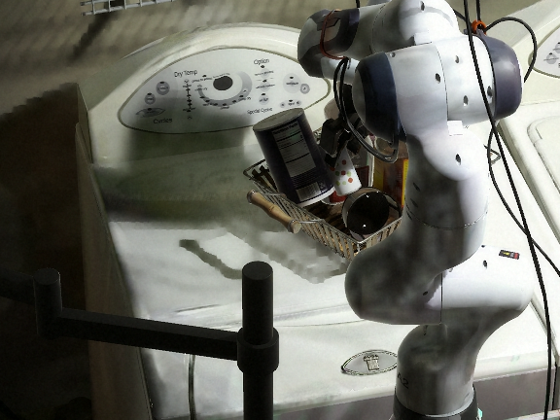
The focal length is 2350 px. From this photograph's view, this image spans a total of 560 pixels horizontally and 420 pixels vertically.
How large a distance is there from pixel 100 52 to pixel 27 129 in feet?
0.644

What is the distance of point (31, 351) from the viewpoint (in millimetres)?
4465

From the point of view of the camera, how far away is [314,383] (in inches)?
137.81

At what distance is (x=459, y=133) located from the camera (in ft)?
9.730

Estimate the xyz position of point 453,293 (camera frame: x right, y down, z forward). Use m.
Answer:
(0.232, 0.111, 3.143)

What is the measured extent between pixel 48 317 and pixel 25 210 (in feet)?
4.931

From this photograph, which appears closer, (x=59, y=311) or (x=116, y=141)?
(x=59, y=311)

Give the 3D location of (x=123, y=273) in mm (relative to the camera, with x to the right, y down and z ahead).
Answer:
(-240, 98, 3605)

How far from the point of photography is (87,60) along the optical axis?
4.118 metres

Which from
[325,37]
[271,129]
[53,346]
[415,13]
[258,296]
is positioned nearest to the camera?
[258,296]

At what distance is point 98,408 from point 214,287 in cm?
70.1

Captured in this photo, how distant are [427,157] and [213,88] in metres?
0.949

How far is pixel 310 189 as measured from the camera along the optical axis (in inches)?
142.46

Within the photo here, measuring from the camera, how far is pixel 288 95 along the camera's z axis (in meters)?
3.877

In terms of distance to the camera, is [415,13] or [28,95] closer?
[415,13]

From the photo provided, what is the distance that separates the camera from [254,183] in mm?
3645

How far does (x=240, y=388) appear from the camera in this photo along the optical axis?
3.483 metres

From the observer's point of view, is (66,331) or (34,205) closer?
(66,331)

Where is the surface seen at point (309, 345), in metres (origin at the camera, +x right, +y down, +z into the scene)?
(0.045, 0.204, 3.523)

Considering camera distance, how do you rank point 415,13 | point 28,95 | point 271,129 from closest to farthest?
point 415,13 → point 271,129 → point 28,95

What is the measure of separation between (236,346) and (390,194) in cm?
95.8

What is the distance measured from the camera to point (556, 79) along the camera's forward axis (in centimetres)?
396.3

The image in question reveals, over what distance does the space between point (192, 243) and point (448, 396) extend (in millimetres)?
595
